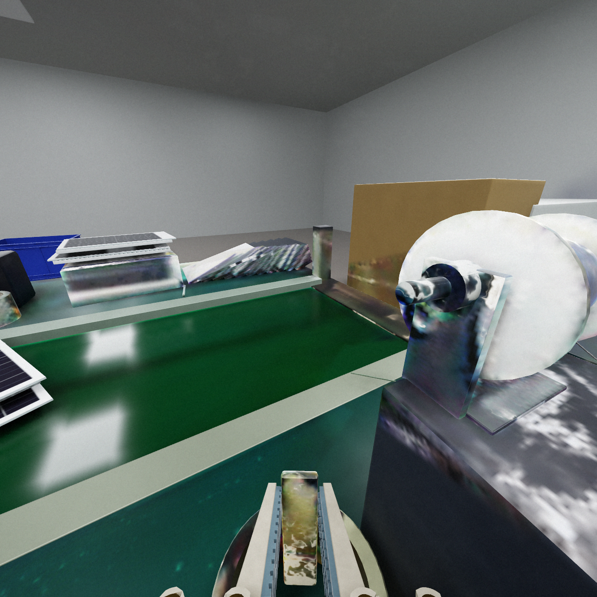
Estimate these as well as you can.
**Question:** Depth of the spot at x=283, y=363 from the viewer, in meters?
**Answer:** The distance from the camera to the spot at x=283, y=363 is 0.435 meters.

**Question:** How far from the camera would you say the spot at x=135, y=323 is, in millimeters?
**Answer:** From the viewpoint of this photo, the spot at x=135, y=323 is 571 millimeters away.

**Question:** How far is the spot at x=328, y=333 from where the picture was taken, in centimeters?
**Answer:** The spot at x=328, y=333 sits 52.9 centimeters from the camera.

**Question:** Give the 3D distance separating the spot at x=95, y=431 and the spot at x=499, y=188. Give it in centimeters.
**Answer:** A string stretched from the spot at x=95, y=431 to the spot at x=499, y=188 would measure 171.3 centimeters.

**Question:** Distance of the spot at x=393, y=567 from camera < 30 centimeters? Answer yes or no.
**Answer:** Yes.

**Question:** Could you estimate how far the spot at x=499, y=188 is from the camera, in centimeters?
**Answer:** The spot at x=499, y=188 has a depth from the camera of 123.5 centimeters.

